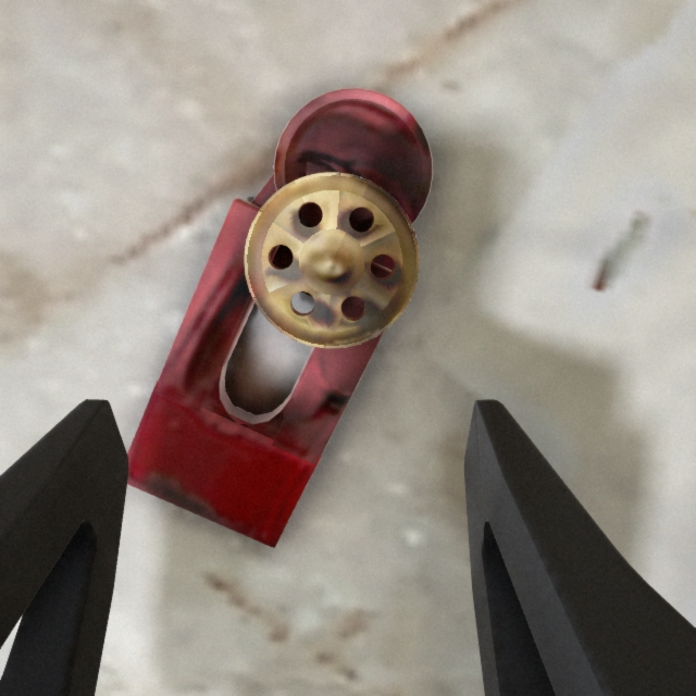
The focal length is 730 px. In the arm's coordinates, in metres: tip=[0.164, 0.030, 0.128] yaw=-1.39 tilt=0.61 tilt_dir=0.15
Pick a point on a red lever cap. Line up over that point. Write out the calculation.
Red lever cap: at (312, 232)
Spot straight below the gripper: (307, 366)
Error right in the picture: about 0.002 m
Error up in the picture: about 0.026 m
Picture right, in the arm's axes = (cos(yaw), sin(yaw)) = (cos(-1.39), sin(-1.39)) = (0.180, -0.984)
Picture up, in the arm's axes = (-sin(yaw), cos(yaw)) = (0.984, 0.180)
Move = error right * picture right + error up * picture up = 0.002 * (0.180, -0.984) + 0.026 * (0.984, 0.180) = (0.026, 0.003) m
Goal = tip + move = (0.164, 0.030) + (0.026, 0.003) = (0.190, 0.033) m
Length of the move = sqrt(0.026^2 + 0.003^2) = 0.026 m
Lined up to begin with (within 0.02 m)? 0.026 >= 0.02, so no
